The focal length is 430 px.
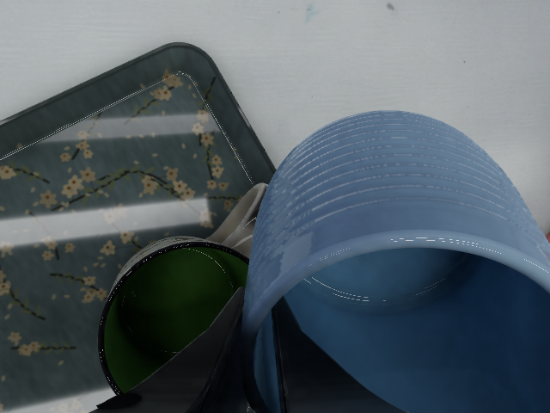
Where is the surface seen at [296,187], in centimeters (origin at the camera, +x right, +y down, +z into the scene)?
(0.7, -0.6, 13.5)

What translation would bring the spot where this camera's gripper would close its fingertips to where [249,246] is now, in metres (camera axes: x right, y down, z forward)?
(-0.009, 0.000, 0.122)

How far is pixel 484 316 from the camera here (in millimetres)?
166

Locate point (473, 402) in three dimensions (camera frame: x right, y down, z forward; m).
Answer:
(0.065, 0.064, 0.143)

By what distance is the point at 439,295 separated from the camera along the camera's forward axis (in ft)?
0.639

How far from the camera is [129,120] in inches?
13.60

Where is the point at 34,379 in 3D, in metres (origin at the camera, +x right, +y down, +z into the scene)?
(-0.176, 0.127, 0.318)

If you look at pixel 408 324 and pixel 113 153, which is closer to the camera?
pixel 408 324

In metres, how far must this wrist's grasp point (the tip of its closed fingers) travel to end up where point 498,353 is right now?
0.086

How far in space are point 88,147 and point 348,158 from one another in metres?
0.267

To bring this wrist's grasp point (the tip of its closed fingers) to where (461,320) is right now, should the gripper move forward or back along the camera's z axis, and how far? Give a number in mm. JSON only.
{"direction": "forward", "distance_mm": 37}

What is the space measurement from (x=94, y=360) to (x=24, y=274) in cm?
8.2

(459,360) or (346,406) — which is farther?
(459,360)

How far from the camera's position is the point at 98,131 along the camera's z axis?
13.32 inches

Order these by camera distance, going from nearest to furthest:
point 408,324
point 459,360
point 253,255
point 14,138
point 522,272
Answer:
1. point 522,272
2. point 253,255
3. point 459,360
4. point 408,324
5. point 14,138

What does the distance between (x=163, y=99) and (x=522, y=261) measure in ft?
1.033

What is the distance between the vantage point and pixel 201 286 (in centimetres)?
34.8

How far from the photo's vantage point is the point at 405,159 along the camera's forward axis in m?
0.121

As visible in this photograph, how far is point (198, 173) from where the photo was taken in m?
0.360

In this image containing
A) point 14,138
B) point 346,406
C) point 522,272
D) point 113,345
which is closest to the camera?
point 346,406

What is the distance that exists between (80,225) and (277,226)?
0.840 feet

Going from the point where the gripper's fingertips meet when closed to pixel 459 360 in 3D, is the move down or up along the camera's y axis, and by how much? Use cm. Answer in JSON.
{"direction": "down", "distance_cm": 3.3}

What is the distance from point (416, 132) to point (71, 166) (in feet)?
0.916

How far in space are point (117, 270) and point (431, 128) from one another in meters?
0.273

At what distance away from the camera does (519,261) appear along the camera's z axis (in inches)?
3.60

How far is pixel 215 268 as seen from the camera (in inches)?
13.88

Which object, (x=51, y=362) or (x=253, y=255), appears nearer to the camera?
(x=253, y=255)
